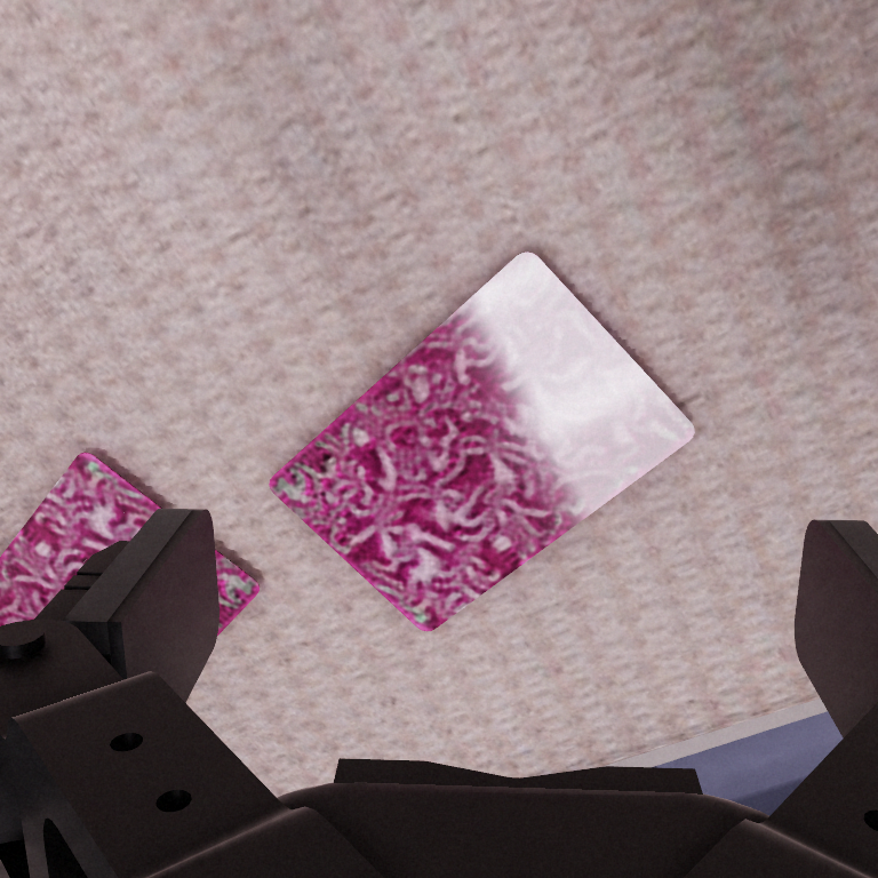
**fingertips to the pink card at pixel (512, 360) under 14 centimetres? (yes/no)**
yes

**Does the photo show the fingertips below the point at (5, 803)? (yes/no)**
no

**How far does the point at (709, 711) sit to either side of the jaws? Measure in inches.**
right: 2.2 inches

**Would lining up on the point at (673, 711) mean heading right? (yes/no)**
yes

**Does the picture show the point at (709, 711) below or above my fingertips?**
below

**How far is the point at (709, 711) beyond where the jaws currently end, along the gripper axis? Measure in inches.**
about 3.4 inches

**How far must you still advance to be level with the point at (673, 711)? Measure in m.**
about 0.088 metres

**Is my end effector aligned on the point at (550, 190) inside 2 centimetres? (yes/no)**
no

